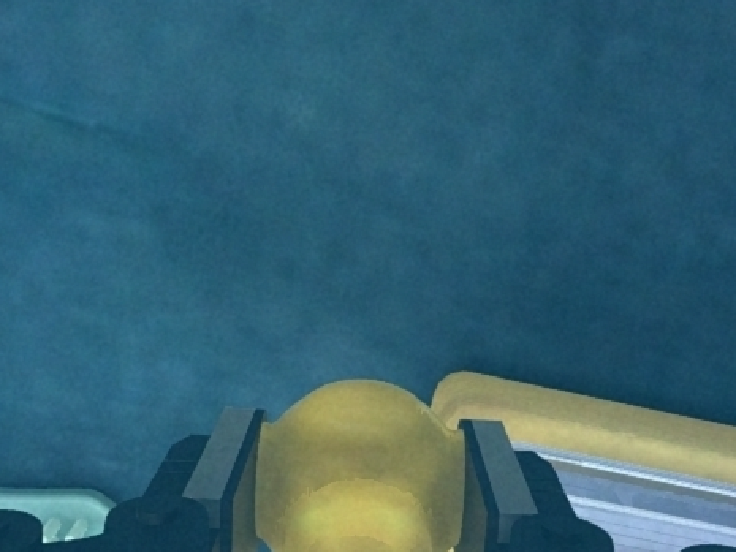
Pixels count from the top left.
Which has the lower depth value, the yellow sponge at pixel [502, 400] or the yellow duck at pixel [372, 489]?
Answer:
the yellow duck
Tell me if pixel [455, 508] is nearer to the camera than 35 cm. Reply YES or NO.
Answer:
YES
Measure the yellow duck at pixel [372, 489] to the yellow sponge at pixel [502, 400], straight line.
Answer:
roughly 9.1 cm
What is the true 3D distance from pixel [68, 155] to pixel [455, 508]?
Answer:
roughly 14.1 cm
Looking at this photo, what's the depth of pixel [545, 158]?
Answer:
roughly 23.4 cm
